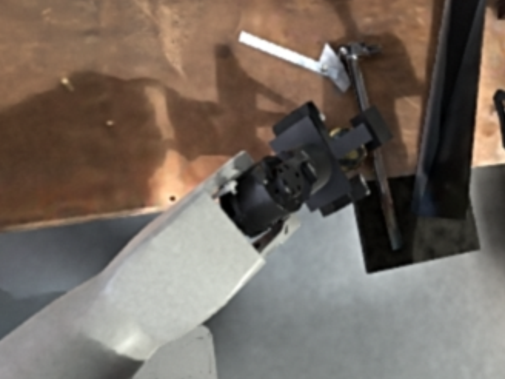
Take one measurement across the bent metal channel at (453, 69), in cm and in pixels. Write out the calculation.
Physical size ~ 6.9 cm
Endpoints: (434, 67), (480, 72)
Size in the image = sqrt((480 - 434)**2 + (72 - 67)**2) = 46 px
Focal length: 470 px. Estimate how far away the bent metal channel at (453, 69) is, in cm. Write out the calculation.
Depth = focal length * physical size / size in the image = 470 * 6.9 / 46 = 70.5 cm
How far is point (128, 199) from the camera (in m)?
0.572
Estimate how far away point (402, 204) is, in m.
0.697
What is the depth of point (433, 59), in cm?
74.5
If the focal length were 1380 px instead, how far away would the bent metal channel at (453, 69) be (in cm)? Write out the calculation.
Depth = focal length * physical size / size in the image = 1380 * 6.9 / 46 = 207.0 cm
